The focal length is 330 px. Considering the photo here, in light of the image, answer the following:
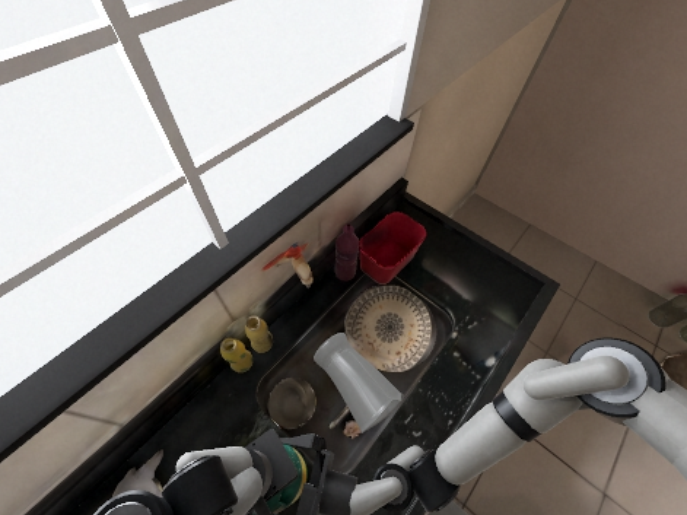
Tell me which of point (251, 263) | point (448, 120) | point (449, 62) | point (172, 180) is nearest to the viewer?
point (172, 180)

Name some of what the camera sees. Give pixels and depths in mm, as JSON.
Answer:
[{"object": "yellow leaf print bottle", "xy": [231, 352], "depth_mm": 738}, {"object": "purple bottle", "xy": [346, 250], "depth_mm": 862}, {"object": "patterned dirty plate", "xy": [384, 318], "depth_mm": 1020}, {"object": "round dish", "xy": [293, 410], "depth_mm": 927}, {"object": "tapered container", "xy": [359, 390], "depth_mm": 839}, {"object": "pale yellow bottle", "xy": [260, 337], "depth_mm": 791}]

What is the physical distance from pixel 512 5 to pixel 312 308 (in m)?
1.11

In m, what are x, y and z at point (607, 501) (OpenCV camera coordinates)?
(1.124, 1.041, 1.425)

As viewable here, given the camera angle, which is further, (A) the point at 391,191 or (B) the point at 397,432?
(A) the point at 391,191

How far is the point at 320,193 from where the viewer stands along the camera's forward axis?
2.379 feet

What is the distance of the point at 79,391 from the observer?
49.1 centimetres

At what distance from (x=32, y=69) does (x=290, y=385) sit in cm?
85.7

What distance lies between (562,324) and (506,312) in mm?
1199

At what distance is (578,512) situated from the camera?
139.9 cm

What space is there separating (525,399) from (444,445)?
140mm

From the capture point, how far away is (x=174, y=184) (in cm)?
47.7

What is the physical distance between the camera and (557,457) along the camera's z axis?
150.9 cm

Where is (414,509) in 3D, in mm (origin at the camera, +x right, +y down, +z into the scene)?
(147, 522, 683)

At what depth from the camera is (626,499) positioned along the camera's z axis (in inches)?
56.34

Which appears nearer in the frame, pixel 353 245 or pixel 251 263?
pixel 251 263

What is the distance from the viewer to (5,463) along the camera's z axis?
19.67 inches

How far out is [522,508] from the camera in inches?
55.08
